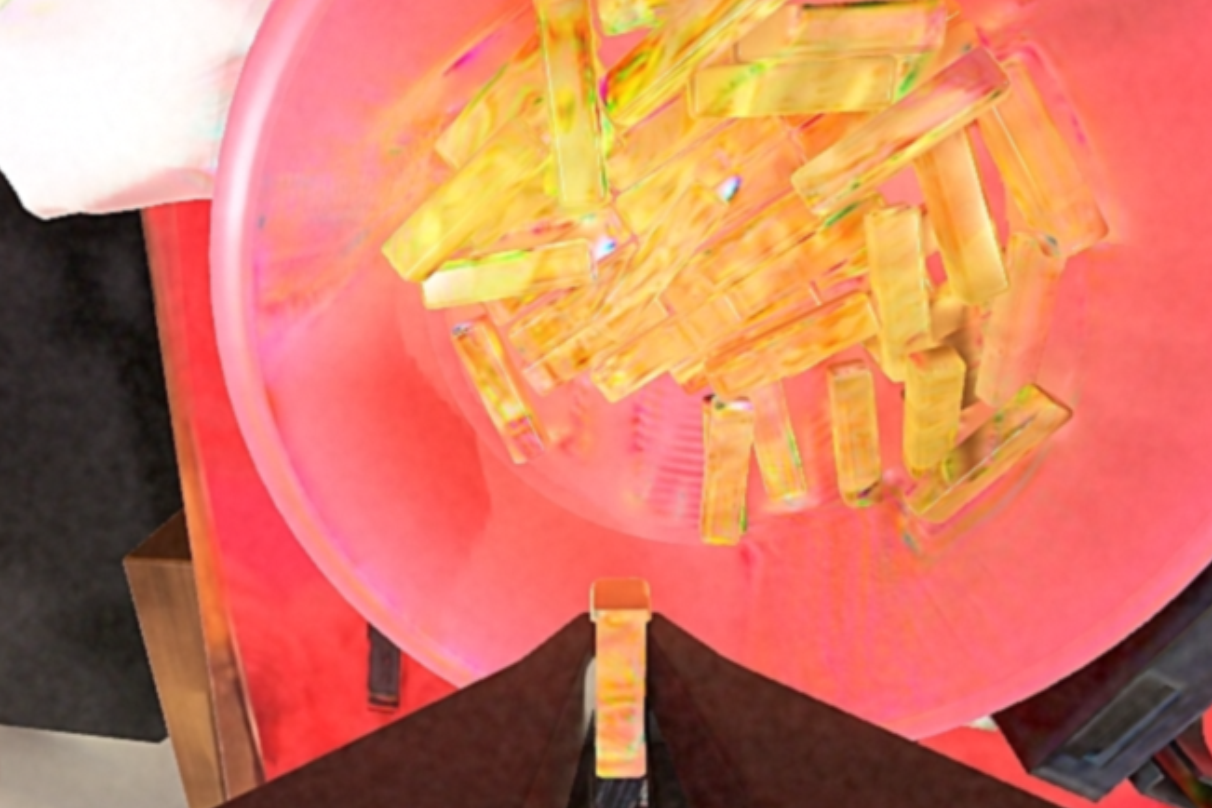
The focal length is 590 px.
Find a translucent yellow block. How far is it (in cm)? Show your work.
Location: (673, 60)
Opposite edges: (676, 9), (717, 55)
Size in the image = sqrt((717 - 676)^2 + (55 - 9)^2) = 62 px
True size ≈ 1.0 cm
Depth = focal length * true size / size in the image = 590 * 1.0 / 62 = 9.5 cm
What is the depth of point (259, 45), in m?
0.08
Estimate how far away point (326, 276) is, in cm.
10.6
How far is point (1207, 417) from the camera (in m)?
0.10
